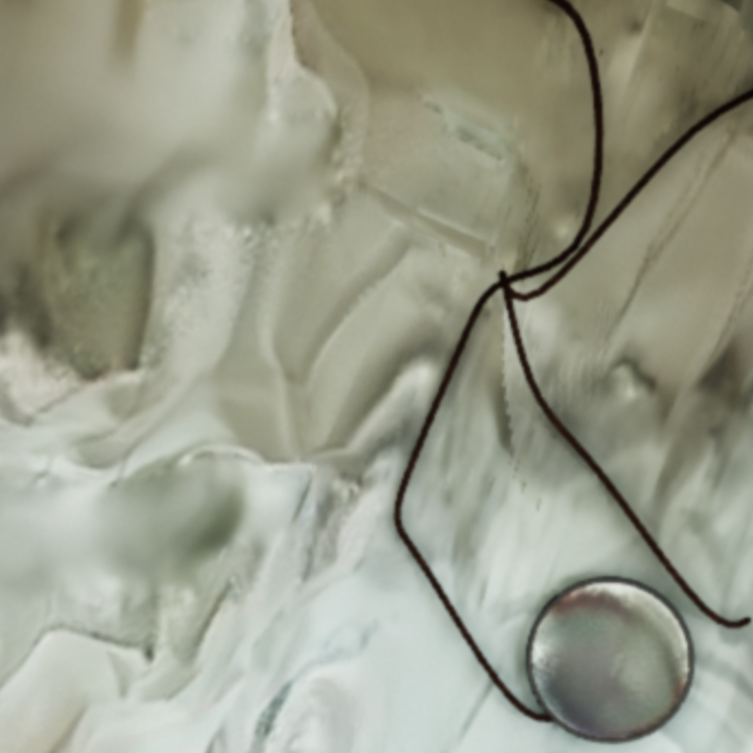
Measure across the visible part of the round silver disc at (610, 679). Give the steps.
Actual size ~ 9.8 cm
Edge pixels: (610, 576), (610, 744)
Apparent size = 744 - 576 = 168 px
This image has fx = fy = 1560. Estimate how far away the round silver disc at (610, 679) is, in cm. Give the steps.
Distance = focal length * actual size / apparent size = 1560 * 9.8 / 168 = 91.0 cm
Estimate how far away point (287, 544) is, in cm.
93.1
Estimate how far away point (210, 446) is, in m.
0.924
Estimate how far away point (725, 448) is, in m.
0.890
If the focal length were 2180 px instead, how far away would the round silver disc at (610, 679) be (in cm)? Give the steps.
Distance = focal length * actual size / apparent size = 2180 * 9.8 / 168 = 127.2 cm
